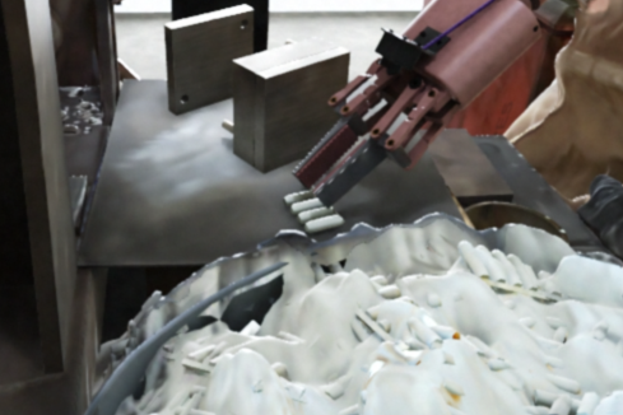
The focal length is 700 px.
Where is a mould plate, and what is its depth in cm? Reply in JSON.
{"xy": [207, 51], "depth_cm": 68.8}
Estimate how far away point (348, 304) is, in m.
0.387
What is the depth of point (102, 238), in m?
0.529
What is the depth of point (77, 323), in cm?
45.7
